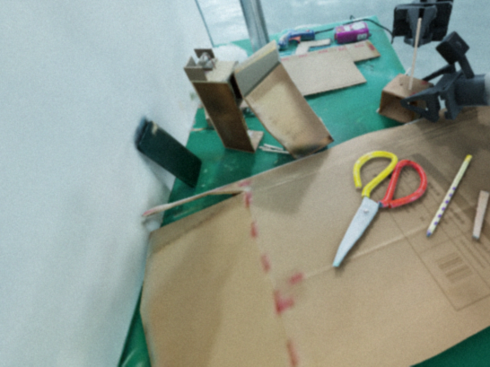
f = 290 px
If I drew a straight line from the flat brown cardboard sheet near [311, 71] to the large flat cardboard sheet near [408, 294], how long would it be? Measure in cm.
61.2
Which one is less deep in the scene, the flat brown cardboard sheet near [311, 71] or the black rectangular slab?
black rectangular slab
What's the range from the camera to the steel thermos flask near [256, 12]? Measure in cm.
87.2
